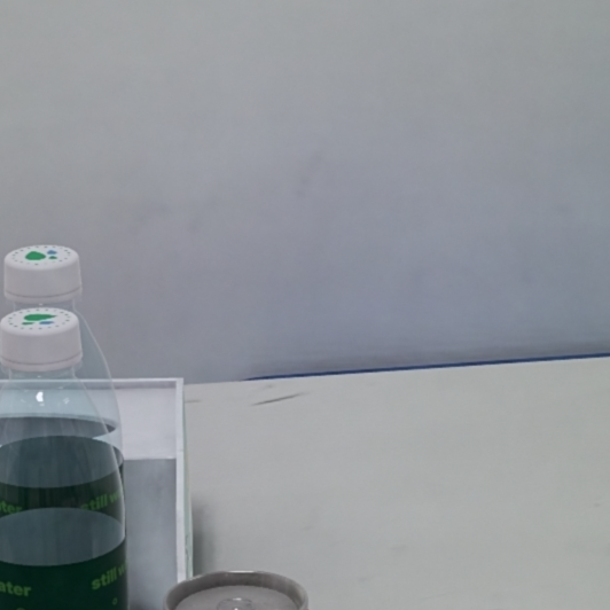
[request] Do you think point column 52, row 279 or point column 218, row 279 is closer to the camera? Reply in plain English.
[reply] Point column 52, row 279 is nearer the lens.
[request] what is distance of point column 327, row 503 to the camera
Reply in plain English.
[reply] 1.58 m from the camera.
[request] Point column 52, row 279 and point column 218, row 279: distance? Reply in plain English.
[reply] 0.56 m
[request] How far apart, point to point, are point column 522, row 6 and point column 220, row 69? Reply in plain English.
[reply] Around 0.18 m.
